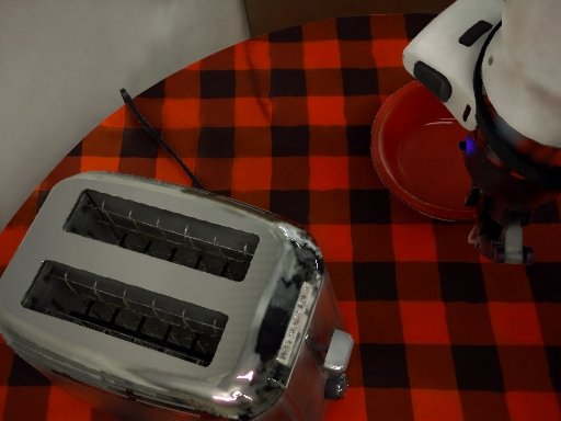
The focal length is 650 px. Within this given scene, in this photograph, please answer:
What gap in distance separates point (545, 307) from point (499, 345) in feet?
0.188

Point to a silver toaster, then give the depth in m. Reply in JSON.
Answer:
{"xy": [242, 288], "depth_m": 0.424}

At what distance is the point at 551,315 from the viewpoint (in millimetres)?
588

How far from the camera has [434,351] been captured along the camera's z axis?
582 mm

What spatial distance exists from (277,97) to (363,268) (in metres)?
0.228

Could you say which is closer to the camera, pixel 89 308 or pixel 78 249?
pixel 78 249

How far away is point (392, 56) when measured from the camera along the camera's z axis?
749 mm

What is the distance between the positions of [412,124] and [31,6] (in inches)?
17.63

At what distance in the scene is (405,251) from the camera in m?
0.631

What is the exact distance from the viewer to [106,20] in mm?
894

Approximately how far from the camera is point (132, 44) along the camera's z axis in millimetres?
974

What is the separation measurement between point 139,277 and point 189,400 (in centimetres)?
8.8

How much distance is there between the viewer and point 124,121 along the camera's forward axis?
0.739 meters

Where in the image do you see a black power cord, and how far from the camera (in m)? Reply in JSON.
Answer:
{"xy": [125, 92], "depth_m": 0.748}

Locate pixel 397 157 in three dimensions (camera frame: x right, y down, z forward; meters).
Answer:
(0.119, -0.054, 0.665)

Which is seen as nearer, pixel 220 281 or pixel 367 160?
pixel 220 281

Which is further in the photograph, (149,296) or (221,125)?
(221,125)

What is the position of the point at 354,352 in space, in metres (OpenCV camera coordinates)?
(0.066, 0.127, 0.587)

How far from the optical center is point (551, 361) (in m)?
0.569
